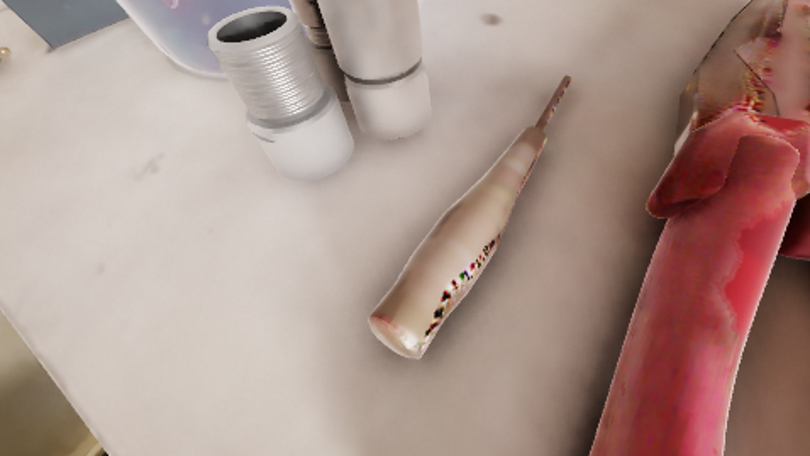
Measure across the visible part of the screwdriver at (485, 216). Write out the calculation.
Actual size ≈ 1.3 cm
Opposite edges: (460, 198), (504, 230)
Apparent size = sqrt((504 - 460)^2 + (230 - 198)^2) = 54 px
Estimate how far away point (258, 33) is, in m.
0.088
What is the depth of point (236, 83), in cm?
8.2
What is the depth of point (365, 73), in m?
0.093
